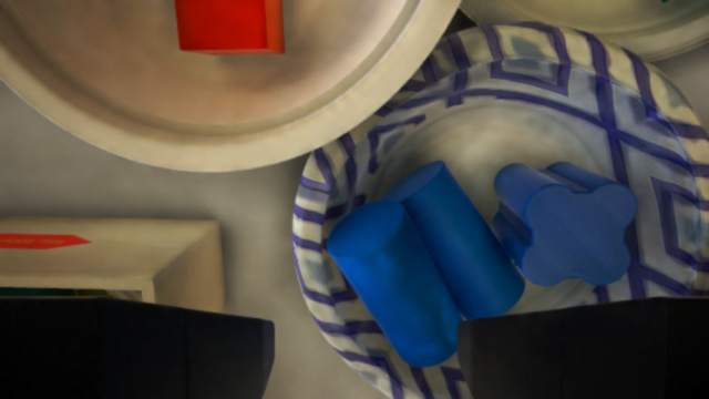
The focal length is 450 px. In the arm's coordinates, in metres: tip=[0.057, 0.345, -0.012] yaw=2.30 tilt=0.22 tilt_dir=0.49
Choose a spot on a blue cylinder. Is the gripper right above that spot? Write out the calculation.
Blue cylinder: pixel (381, 248)
Spot straight below the gripper: (368, 288)
Gap right in the image ≈ 0.005 m
Gap up in the image ≈ 0.016 m
Image right, in the arm's axes = (cos(yaw), sin(yaw)) = (cos(2.30), sin(2.30)) = (-0.666, 0.746)
Image up, in the arm's axes = (-sin(yaw), cos(yaw)) = (-0.746, -0.666)
Move = gap right × image right + gap up × image up = 0.005 × (-0.666, 0.746) + 0.016 × (-0.746, -0.666) = (-0.015, -0.007) m
Target = tip + move = (0.057, 0.345) + (-0.015, -0.007) = (0.042, 0.338) m
Length of the move = √((-0.015)² + (-0.007)²) = 0.017 m
Lined up (within 0.02 m)? 0.017 < 0.02, so yes
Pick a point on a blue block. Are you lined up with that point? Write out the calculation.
Blue block: pixel (568, 202)
Spot straight below the gripper: (368, 288)
Gap right in the image ≈ 0.066 m
Gap up in the image ≈ 0.028 m
Image right, in the arm's axes = (cos(yaw), sin(yaw)) = (cos(2.30), sin(2.30)) = (-0.666, 0.746)
Image up, in the arm's axes = (-sin(yaw), cos(yaw)) = (-0.746, -0.666)
Move = gap right × image right + gap up × image up = 0.066 × (-0.666, 0.746) + 0.028 × (-0.746, -0.666) = (-0.065, 0.031) m
Target = tip + move = (0.057, 0.345) + (-0.065, 0.031) = (-0.008, 0.376) m
Length of the move = √((-0.065)² + 0.031²) = 0.072 m
Lined up (within 0.02 m)? 0.072 ≥ 0.02, so no
